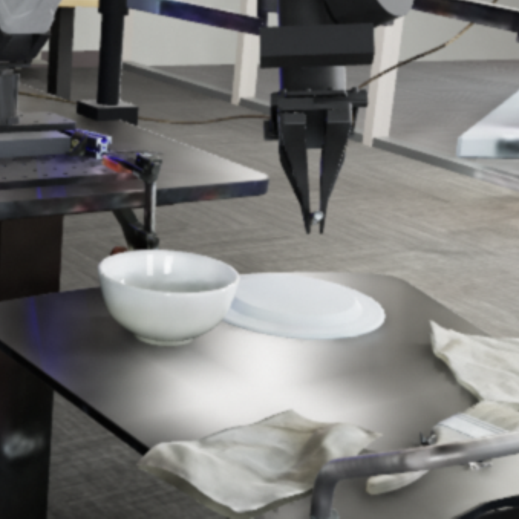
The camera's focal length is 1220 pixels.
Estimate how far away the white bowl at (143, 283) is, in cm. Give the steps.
Physical size ≈ 12.0 cm
Edge pixels: (102, 297), (233, 297)
Size in pixels = 233 - 102 = 131 px
Distance = focal length · physical size / size in pixels = 1220 · 12.0 / 131 = 111.8 cm
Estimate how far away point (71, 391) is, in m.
1.01
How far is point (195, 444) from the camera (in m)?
0.91
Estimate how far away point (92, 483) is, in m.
2.33
